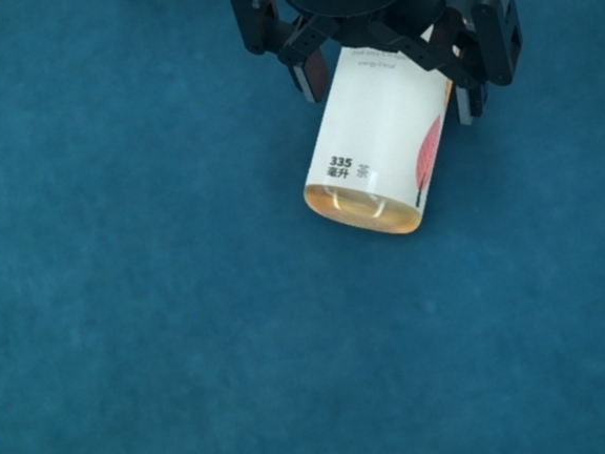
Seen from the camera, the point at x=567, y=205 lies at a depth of four hundred thirty-five millimetres.
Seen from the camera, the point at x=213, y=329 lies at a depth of four hundred ninety millimetres.
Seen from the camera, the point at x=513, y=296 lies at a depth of four hundred thirty-five millimetres.
